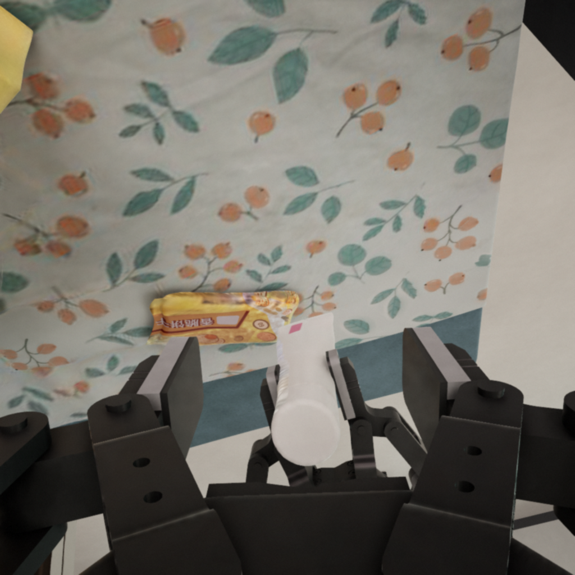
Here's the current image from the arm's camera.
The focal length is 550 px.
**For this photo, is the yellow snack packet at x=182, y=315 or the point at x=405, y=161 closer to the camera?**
the point at x=405, y=161

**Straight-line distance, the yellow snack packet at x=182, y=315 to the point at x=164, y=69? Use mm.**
roughly 273 millimeters

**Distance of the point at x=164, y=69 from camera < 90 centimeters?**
yep

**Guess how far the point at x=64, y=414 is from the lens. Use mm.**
roughly 744 millimeters

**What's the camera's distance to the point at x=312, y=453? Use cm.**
roughly 25.5 centimeters

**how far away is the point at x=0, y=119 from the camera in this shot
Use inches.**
roughly 15.7 inches

